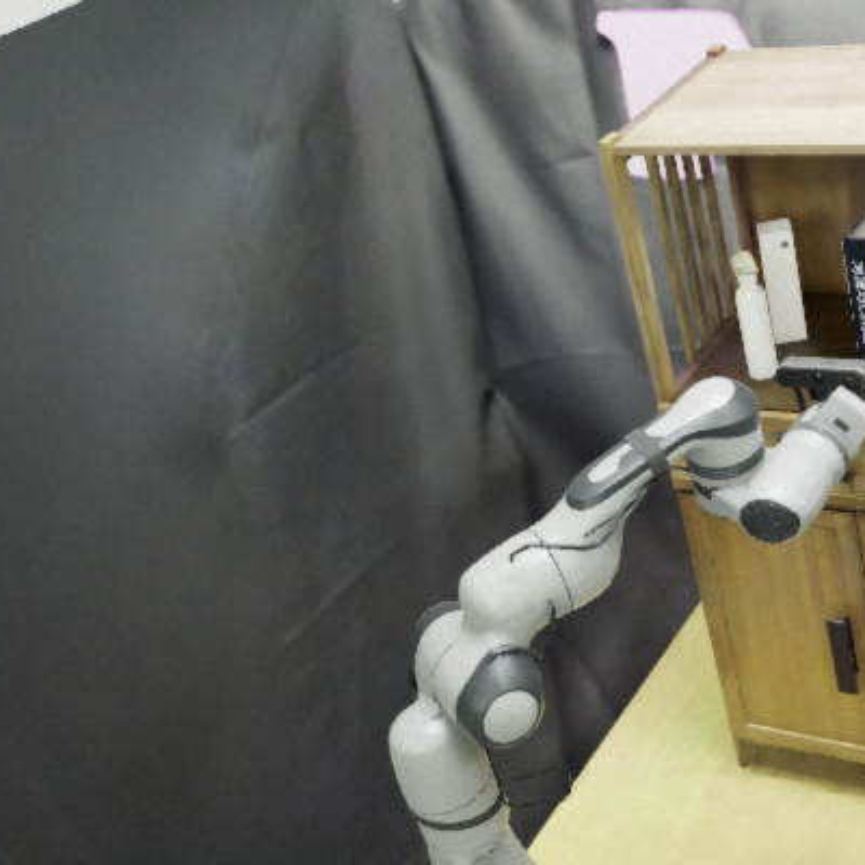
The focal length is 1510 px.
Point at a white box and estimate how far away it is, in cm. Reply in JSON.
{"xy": [777, 267], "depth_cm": 215.5}
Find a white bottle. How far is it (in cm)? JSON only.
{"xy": [755, 318], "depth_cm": 209.0}
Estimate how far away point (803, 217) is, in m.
2.275
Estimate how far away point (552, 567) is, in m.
1.731
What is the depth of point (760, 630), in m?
2.304
